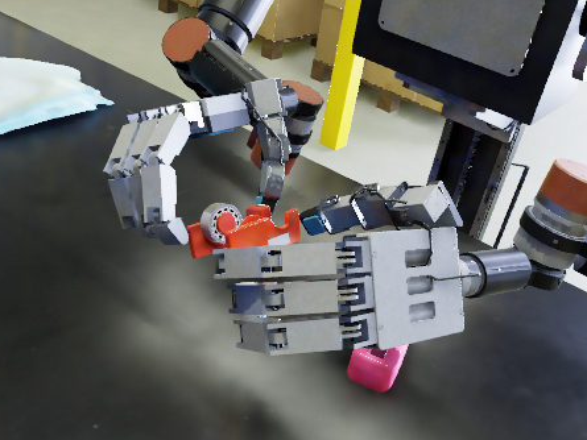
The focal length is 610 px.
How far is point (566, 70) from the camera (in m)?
0.85
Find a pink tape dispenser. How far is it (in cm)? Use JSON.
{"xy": [381, 372], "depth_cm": 69.0}
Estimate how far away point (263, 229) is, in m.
0.61
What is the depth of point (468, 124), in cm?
112.7
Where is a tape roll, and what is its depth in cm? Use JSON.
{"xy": [210, 228], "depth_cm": 63.2}
